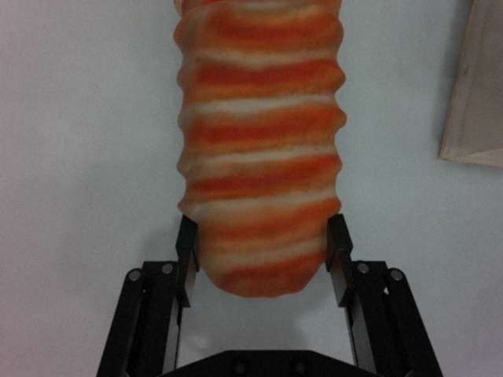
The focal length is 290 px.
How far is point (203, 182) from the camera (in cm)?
10.9
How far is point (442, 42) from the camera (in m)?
0.152
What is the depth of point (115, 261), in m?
0.166
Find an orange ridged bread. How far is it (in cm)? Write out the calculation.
Location: (237, 140)
Edge pixels: (182, 150), (335, 146)
Size in pixels = √((335 − 182)² + (150 − 146)²) = 153 px
True size ≈ 5.9 cm
Depth = focal length × true size / size in pixels = 290 × 5.9 / 153 = 11.2 cm
